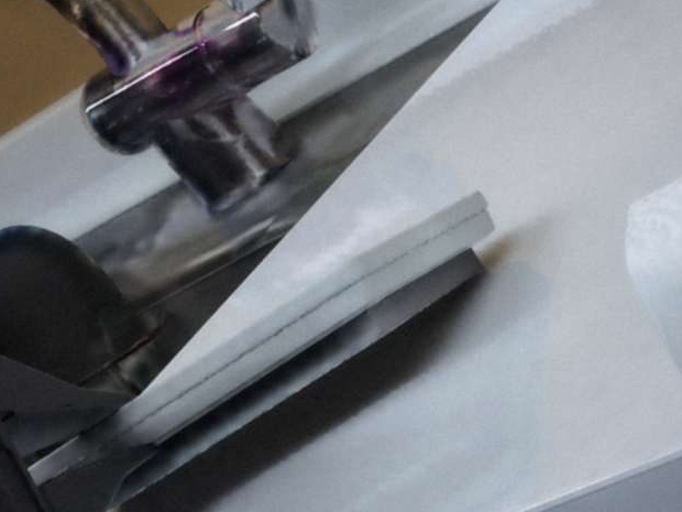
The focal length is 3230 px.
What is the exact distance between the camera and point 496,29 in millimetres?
1323

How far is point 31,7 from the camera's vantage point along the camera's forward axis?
171.4 centimetres

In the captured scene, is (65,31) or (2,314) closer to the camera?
(2,314)

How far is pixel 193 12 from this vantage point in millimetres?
1652

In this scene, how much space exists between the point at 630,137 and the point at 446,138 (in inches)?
7.98

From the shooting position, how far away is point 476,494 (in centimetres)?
80.3

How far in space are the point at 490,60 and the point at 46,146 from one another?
1.708 feet

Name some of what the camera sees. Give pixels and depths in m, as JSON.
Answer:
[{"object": "faucet", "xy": [212, 62], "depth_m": 1.453}, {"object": "flat rectangular box", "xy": [166, 412], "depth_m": 0.945}]

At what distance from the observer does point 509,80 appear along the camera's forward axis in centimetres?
121.4

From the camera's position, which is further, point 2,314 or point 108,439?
point 2,314

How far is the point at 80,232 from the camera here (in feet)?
5.369

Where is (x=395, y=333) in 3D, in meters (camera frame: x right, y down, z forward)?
(0.017, 0.024, 1.003)

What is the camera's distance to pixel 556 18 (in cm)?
125.6

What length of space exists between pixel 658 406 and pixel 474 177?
0.356 meters

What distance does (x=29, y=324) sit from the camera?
1541mm

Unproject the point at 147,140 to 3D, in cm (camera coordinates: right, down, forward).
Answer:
(-9.0, -5.4, 150.0)

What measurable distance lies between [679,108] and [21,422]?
0.765ft

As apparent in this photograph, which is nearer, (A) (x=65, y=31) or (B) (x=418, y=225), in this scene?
(B) (x=418, y=225)
